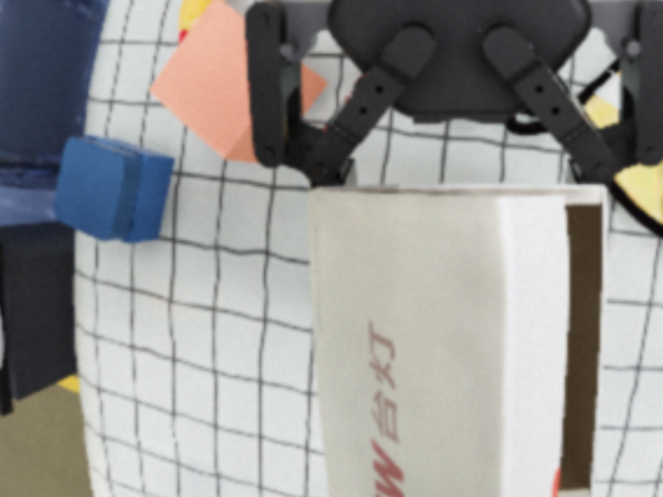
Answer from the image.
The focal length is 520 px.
(1) Is point <342, 262> located more distant from the camera compared to the small blue block near <115, 171>? Return a boolean.
Solution: false
(2) How much further from the lens than the white lamp box near <454, 449> is point <26, 19> in centimeters?
Solution: about 35.8 cm
(3) please estimate depth for point <31, 255>
Use centimeters.
Solution: about 47.2 cm
(4) which is nearer, point <278, 85> or point <29, 337>
Solution: point <278, 85>
